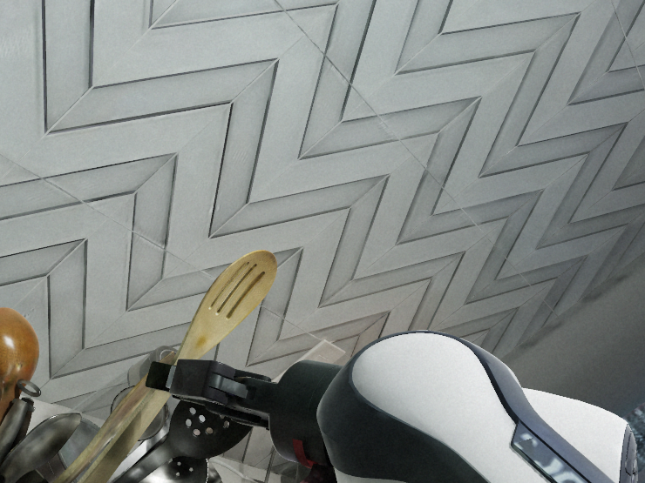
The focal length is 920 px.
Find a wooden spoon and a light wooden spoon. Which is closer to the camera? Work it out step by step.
Wooden spoon: at (6, 339), depth ≈ 81.4 cm
Light wooden spoon: at (260, 271), depth ≈ 73.6 cm
Depths: 73.6 < 81.4
Answer: light wooden spoon
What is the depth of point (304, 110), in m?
1.065
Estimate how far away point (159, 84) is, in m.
0.950
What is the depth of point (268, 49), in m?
0.972
